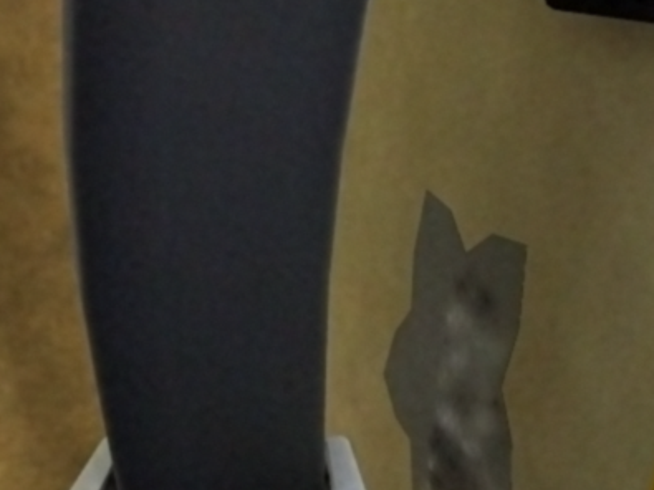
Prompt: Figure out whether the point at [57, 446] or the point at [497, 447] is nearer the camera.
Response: the point at [497, 447]

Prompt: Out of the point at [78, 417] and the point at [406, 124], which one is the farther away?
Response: the point at [78, 417]

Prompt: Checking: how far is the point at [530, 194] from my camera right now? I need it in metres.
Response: 0.139 m

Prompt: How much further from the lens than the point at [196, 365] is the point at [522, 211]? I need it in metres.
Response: 0.055 m

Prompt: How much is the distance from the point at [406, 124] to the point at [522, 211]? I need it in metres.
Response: 0.050 m

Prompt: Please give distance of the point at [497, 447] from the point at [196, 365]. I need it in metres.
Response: 0.097 m

